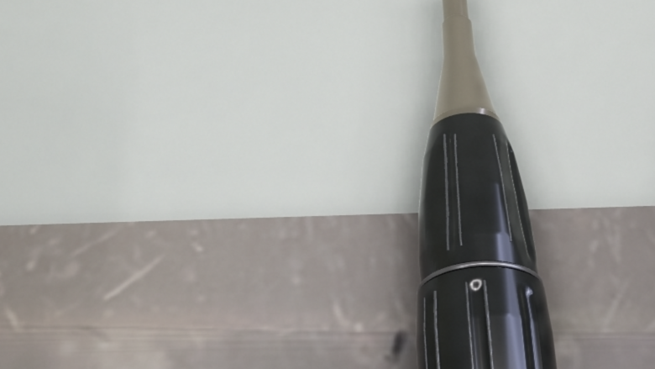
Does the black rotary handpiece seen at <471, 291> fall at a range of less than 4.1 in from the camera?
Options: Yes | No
No
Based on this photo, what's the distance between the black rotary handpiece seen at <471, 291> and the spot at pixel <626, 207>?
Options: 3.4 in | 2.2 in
2.2 in
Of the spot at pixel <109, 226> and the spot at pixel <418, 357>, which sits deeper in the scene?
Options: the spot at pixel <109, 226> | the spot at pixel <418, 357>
the spot at pixel <109, 226>
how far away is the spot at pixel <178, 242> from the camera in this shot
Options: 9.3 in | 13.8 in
9.3 in
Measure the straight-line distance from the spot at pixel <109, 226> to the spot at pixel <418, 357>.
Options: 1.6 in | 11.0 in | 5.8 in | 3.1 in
3.1 in
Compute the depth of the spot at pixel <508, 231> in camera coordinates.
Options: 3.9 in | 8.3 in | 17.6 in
8.3 in
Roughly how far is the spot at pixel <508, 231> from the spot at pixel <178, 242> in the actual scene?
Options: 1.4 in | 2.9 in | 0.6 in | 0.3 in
2.9 in
